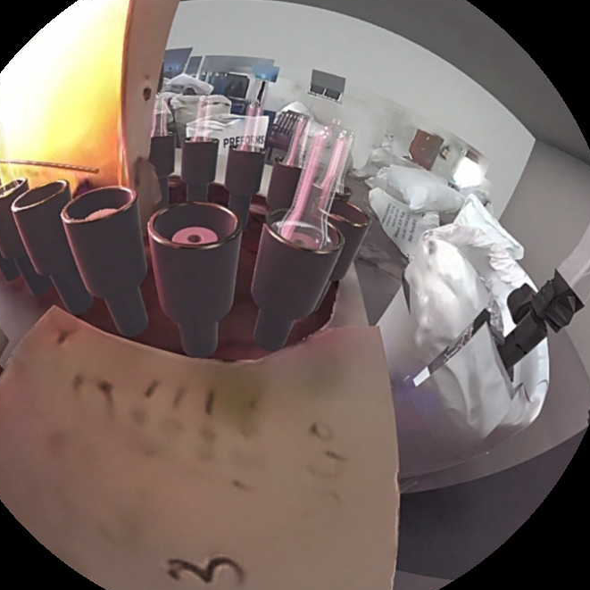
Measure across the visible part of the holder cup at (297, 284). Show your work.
Real span ≈ 3.6 cm
Edge pixels: (254, 272), (322, 292)
Apparent span = √((322 - 254)² + (292 - 272)²) = 71 px
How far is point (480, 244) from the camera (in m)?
0.46
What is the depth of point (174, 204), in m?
0.10
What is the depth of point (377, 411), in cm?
10.8
